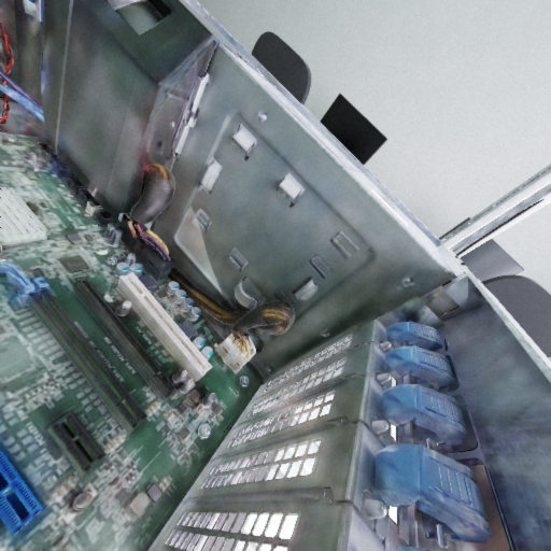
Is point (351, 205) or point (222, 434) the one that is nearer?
point (351, 205)

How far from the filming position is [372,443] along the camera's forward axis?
6.2 centimetres

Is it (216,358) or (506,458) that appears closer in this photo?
(506,458)

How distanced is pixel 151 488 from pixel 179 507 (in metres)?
0.021

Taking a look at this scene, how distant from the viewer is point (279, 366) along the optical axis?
171mm

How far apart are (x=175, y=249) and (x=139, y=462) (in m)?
0.136

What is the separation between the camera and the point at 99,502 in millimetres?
95

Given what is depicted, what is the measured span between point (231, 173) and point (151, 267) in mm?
97

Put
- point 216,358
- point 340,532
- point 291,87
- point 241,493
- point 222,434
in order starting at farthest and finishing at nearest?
point 291,87 > point 216,358 > point 222,434 > point 241,493 > point 340,532

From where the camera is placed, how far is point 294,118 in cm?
10.8

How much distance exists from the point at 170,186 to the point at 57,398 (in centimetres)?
12.7

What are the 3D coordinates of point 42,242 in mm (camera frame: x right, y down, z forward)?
(-151, -21, 143)

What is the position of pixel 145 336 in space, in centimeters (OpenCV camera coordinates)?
(-8.6, 4.0, 14.6)

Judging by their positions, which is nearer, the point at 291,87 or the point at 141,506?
the point at 141,506

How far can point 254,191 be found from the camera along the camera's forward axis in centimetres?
13.2

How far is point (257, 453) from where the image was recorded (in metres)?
0.095

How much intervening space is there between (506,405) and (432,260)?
6.0 cm

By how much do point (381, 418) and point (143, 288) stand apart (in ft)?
0.495

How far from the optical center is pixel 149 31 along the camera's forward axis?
0.362 feet

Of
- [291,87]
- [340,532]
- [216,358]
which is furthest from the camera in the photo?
[291,87]

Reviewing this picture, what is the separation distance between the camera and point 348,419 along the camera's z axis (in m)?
0.071

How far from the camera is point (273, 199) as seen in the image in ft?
0.422

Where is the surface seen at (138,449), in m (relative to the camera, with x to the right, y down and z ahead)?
(-0.070, 0.088, 0.112)
